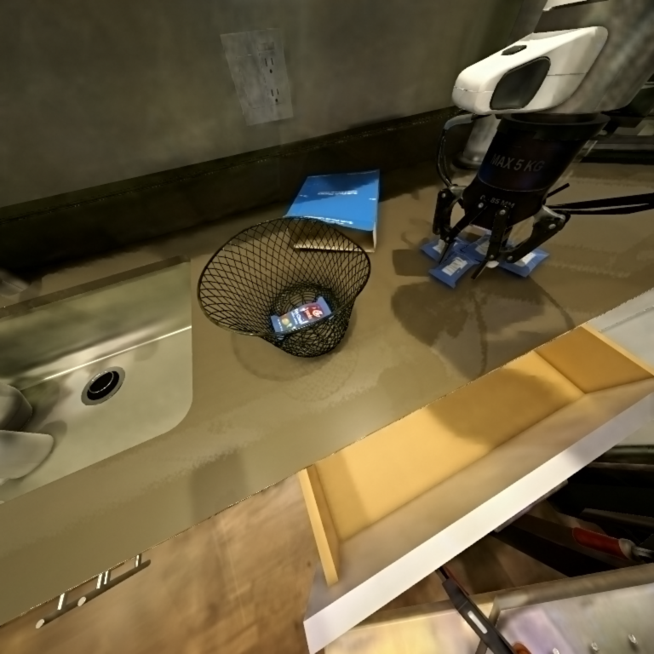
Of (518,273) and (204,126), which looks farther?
(204,126)

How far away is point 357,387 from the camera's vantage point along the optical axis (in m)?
0.239

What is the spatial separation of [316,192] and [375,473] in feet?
1.916

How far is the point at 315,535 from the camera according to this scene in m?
0.221

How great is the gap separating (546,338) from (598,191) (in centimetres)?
51.2

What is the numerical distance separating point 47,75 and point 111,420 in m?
0.651

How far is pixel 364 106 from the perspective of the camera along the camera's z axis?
480 millimetres

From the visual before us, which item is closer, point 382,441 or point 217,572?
point 382,441

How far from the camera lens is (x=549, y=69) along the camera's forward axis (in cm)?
13.6

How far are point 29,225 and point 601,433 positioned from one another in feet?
3.378

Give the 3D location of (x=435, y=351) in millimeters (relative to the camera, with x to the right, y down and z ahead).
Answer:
(148, 33, 258)

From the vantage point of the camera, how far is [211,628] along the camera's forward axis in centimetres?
69.8

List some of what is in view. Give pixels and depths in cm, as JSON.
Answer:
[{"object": "black basket", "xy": [248, 333], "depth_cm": 15.1}, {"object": "snack packets", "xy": [458, 258], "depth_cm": 33.6}]

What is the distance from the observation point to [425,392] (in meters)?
0.229

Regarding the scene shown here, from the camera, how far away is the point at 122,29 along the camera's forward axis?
0.979 feet

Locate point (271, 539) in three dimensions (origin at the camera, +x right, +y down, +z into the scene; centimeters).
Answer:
(-23.9, 91.2, 81.3)

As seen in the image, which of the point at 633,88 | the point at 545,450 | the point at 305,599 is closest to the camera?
the point at 633,88

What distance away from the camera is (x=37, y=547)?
0.592 feet
